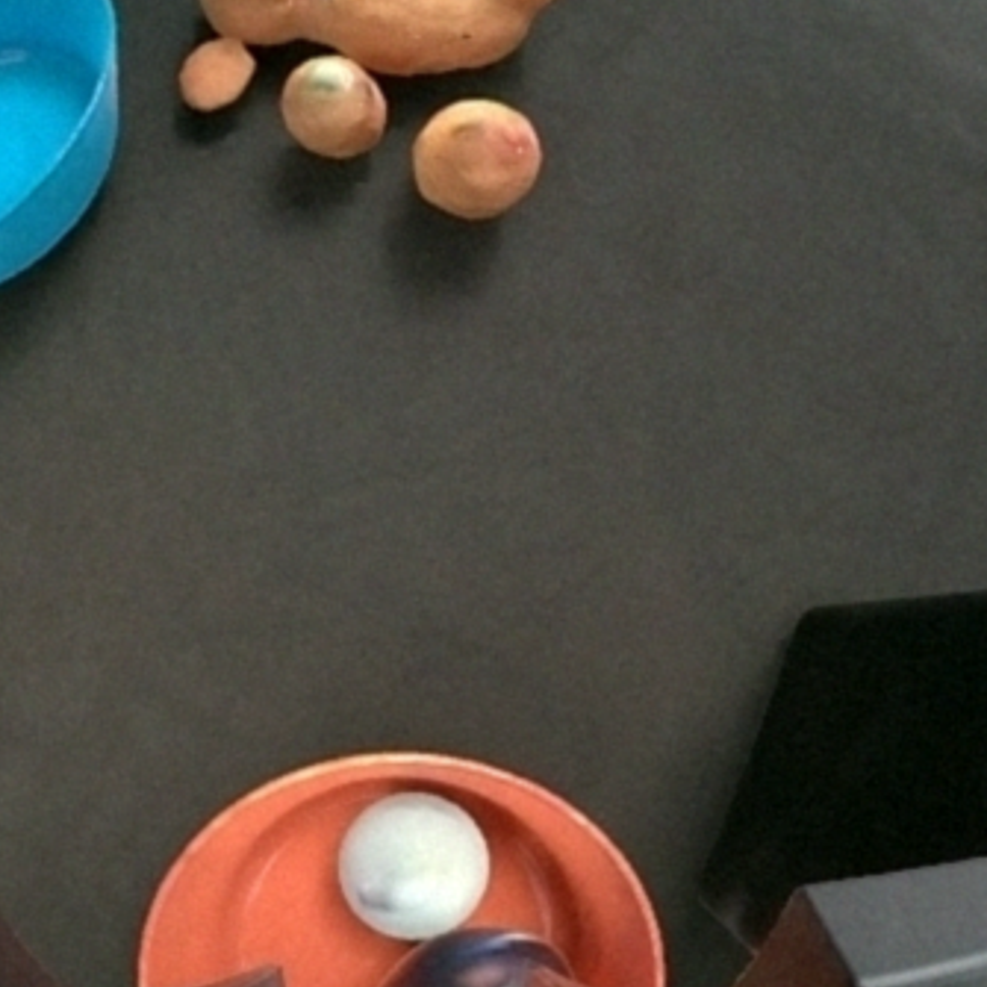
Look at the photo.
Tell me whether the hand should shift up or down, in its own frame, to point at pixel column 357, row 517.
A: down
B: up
B
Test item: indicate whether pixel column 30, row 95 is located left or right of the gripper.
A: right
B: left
B
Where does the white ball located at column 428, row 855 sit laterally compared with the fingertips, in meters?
0.004 metres to the right.
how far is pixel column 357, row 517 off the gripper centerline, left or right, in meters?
0.014 metres to the left.
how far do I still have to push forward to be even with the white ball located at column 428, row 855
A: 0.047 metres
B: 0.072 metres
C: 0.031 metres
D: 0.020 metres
C
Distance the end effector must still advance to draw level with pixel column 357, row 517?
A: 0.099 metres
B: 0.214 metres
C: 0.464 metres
A
